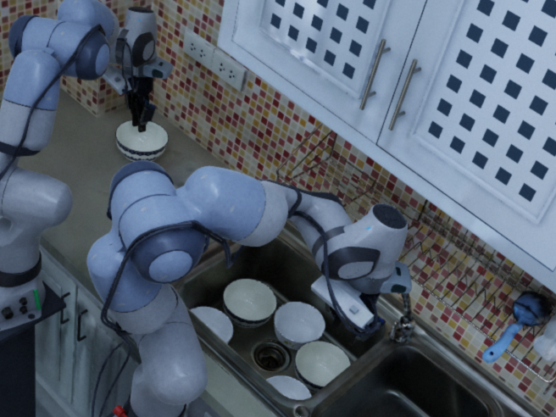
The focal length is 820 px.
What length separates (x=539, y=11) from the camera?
1.26 meters

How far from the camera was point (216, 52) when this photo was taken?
90.50 inches

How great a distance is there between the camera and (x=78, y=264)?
208.0cm

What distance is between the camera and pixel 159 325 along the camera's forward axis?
1.41 metres

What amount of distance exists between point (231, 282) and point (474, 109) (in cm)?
106.7

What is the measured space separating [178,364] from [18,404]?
901 millimetres

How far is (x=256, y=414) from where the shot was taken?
6.083 feet

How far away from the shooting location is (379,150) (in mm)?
1601

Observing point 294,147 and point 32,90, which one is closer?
point 32,90

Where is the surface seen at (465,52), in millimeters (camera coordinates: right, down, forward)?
(314, -260, 1380)

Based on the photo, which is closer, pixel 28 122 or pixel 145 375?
pixel 145 375

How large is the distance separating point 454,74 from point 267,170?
101.4 cm

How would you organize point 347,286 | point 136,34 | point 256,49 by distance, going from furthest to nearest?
point 136,34, point 256,49, point 347,286

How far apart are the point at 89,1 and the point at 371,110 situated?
68.2 cm

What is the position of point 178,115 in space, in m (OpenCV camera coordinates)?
(-0.309, -0.287, 2.547)

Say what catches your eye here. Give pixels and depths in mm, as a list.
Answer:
- white translucent block [546,345]: 1688 mm
- white bowl [296,324]: 2323 mm
- white wall power outlet [192,40]: 2347 mm
- blue utensil [529,303]: 1782 mm

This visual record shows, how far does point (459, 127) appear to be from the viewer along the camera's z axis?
56.96 inches

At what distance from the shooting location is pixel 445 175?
59.43 inches
